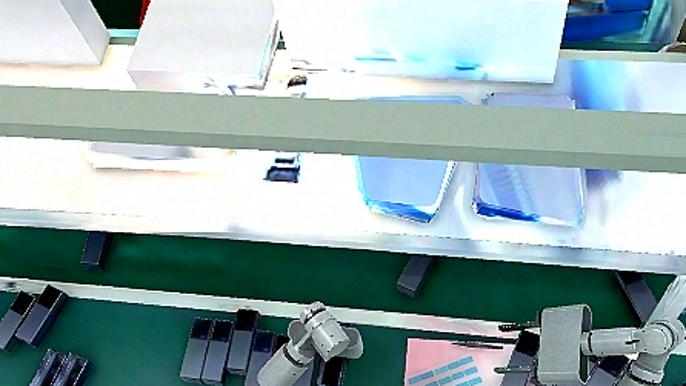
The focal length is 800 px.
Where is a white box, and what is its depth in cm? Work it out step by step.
Pixel: (365, 34)
Edges: (278, 19), (564, 23)
Size in pixels = √((564 - 278)² + (23 - 19)²) = 286 px
True size ≈ 55.8 cm
Distance from the camera = focal length · true size / size in pixels = 800 · 55.8 / 286 = 156.1 cm
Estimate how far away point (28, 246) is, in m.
2.266
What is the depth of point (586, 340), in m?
1.556
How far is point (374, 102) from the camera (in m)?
0.837
